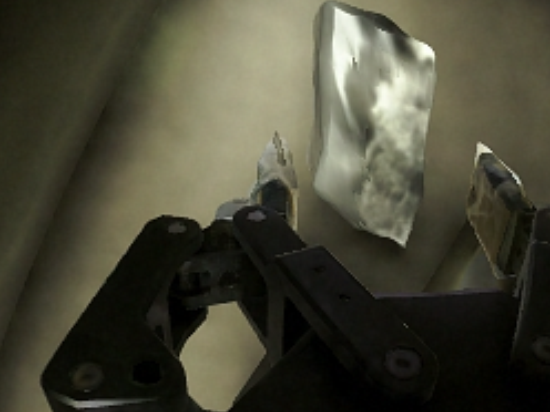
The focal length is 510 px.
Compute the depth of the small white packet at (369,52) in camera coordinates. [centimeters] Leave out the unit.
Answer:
17.2
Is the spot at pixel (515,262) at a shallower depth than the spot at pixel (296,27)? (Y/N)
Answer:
Y.
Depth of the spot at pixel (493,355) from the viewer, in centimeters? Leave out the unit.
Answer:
8.3
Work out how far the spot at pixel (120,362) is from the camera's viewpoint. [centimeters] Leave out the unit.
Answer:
8.0
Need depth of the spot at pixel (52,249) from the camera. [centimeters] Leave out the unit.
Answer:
27.4
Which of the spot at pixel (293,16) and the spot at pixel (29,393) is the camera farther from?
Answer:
spot at pixel (29,393)
